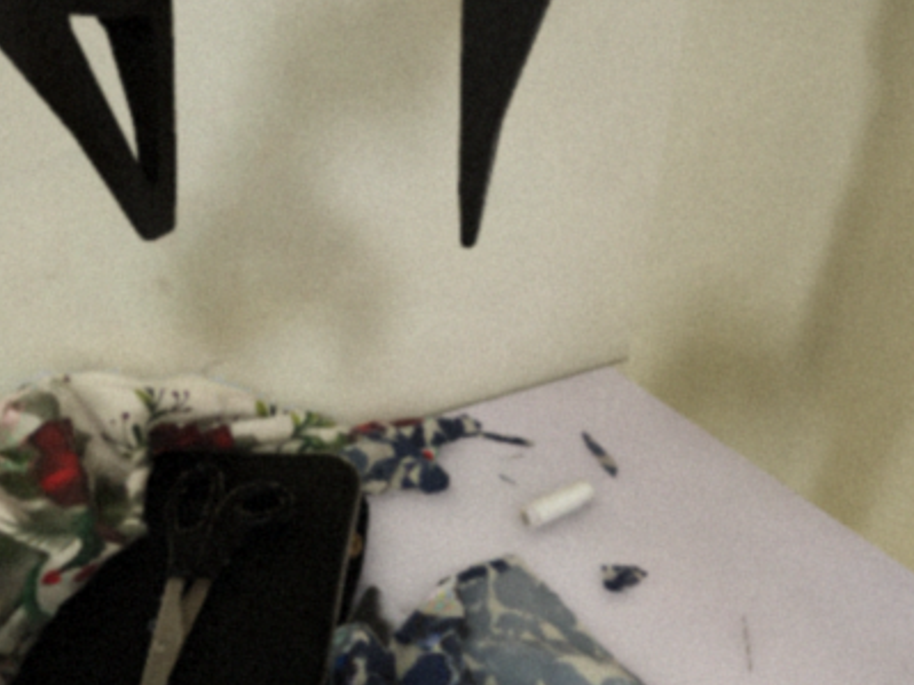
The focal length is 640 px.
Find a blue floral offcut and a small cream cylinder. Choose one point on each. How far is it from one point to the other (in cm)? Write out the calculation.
Blue floral offcut: pixel (402, 461), depth ≈ 48.5 cm
Small cream cylinder: pixel (578, 495), depth ≈ 44.7 cm
Gap across the image ≈ 12.4 cm
Depth gap = 48.5 - 44.7 = 3.8 cm
Distance = √(gap across the image² + depth gap²) = √(12.4² + 3.8²) = 13.0 cm
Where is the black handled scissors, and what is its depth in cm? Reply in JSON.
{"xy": [216, 544], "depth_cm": 35.6}
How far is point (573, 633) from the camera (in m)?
0.362
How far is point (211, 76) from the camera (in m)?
0.371
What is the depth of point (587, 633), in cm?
36.2
